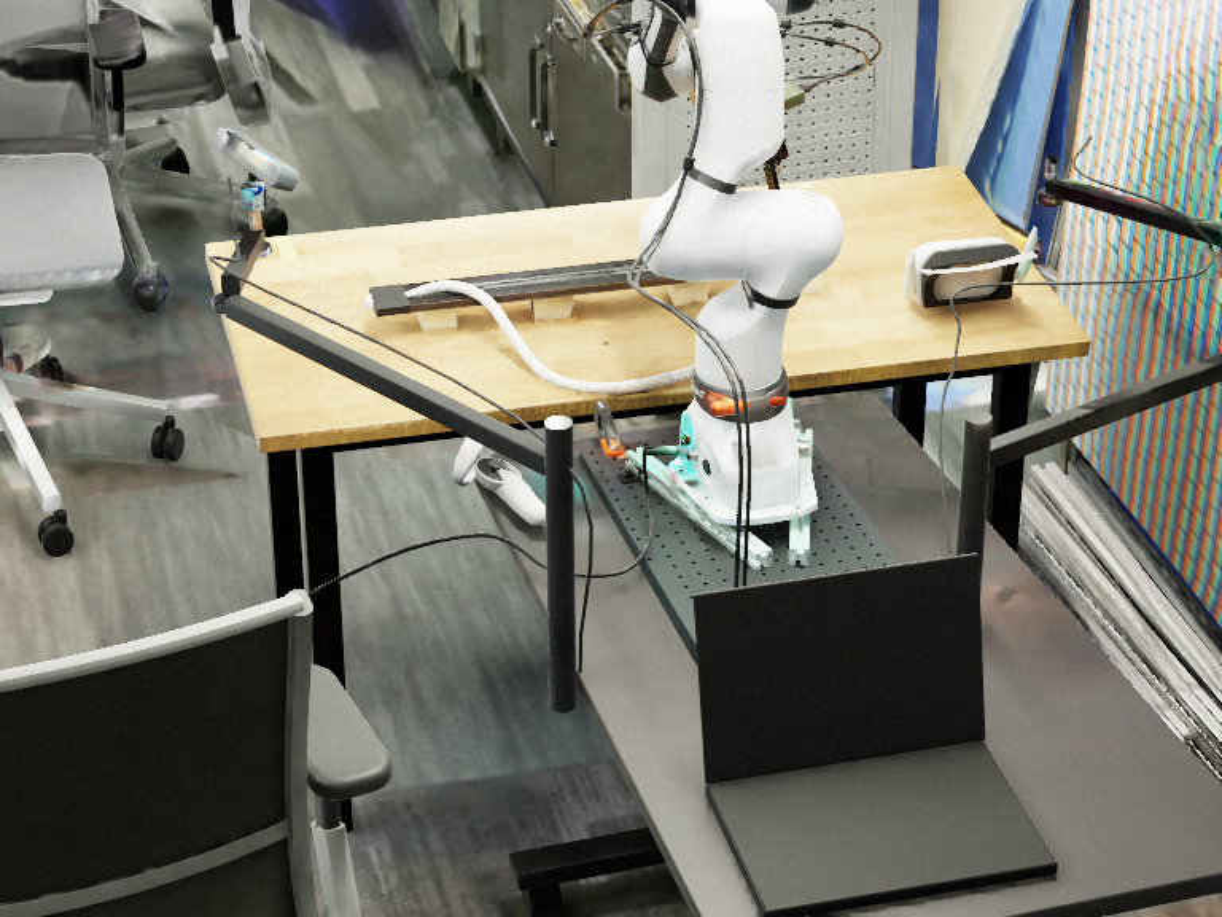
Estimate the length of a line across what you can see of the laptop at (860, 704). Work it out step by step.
Actual size ≈ 38.3 cm
Edges: (838, 573), (893, 902)
Size in pixels = √((893 - 838)² + (902 - 573)²) = 334 px
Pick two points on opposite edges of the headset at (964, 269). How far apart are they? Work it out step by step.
Actual size ≈ 19.1 cm
Edges: (903, 279), (1032, 260)
Size in pixels = √((1032 - 903)² + (279 - 260)²) = 130 px
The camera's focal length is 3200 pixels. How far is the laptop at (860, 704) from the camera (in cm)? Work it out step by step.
Depth = focal length × actual size / size in pixels = 3200 × 38.3 / 334 = 366.9 cm
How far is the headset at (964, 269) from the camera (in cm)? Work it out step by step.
Depth = focal length × actual size / size in pixels = 3200 × 19.1 / 130 = 470.2 cm
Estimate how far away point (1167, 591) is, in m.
5.25
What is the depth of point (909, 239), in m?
4.88
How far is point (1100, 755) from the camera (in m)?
3.74
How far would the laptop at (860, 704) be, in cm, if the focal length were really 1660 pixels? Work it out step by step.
Depth = focal length × actual size / size in pixels = 1660 × 38.3 / 334 = 190.4 cm
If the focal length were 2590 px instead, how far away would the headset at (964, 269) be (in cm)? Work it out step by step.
Depth = focal length × actual size / size in pixels = 2590 × 19.1 / 130 = 380.5 cm
